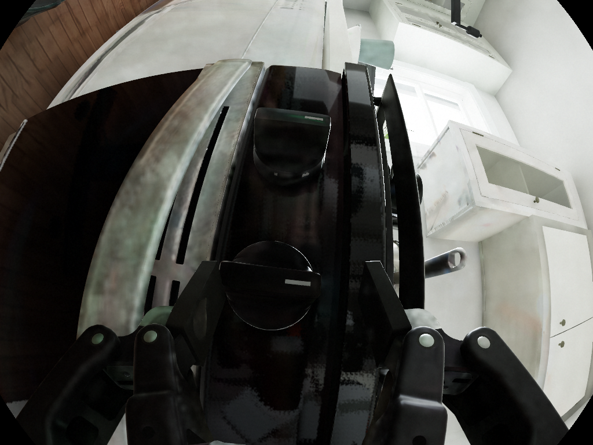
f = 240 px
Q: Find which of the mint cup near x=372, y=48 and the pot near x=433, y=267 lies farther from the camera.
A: the mint cup
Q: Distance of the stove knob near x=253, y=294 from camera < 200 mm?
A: yes
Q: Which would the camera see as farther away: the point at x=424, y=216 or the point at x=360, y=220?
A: the point at x=424, y=216
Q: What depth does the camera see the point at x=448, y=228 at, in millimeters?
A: around 769 mm
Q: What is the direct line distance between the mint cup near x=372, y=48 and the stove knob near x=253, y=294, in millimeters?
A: around 615 mm
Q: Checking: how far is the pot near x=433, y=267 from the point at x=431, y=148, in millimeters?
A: around 803 mm
